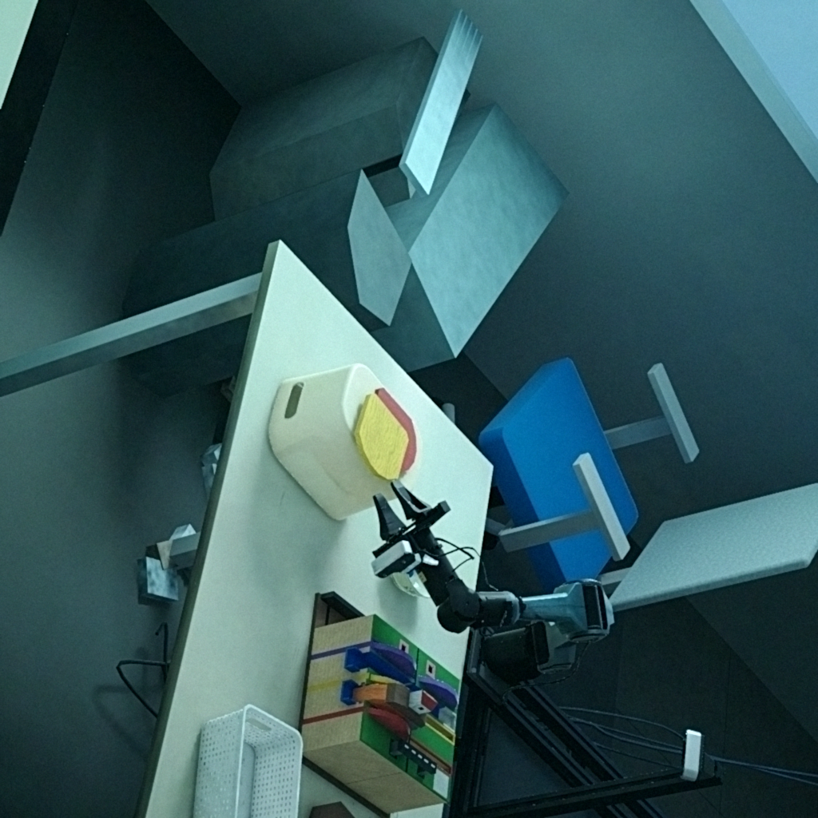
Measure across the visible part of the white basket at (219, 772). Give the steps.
Physical size ≈ 16.6 cm
Edge pixels: (198, 759), (301, 767)
Size in pixels = √((301 − 198)² + (767 − 759)²) = 103 px
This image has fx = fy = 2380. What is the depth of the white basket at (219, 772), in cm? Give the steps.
Depth = focal length × physical size ÷ size in pixels = 2380 × 16.6 ÷ 103 = 383.6 cm
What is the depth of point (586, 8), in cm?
515.0
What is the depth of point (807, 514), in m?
5.330
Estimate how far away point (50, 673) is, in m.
4.490
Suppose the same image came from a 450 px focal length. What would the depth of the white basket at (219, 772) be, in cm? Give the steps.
Depth = focal length × physical size ÷ size in pixels = 450 × 16.6 ÷ 103 = 72.5 cm
